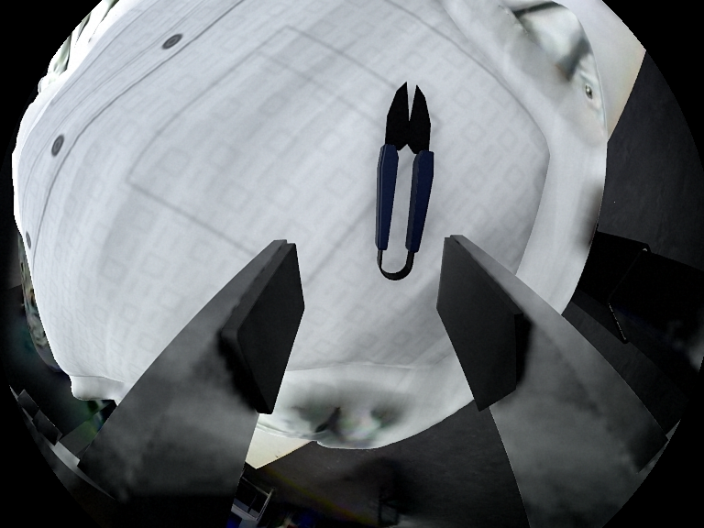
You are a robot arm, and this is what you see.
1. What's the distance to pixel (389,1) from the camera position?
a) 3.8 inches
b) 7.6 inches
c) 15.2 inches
a
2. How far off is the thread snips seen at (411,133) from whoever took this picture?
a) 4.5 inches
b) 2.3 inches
a
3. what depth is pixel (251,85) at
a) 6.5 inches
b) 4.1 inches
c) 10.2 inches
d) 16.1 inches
b
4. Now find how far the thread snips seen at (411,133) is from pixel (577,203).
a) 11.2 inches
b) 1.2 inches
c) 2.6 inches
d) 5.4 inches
d
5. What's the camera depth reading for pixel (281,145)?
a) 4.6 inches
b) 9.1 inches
a
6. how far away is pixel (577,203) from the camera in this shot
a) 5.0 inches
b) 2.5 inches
a
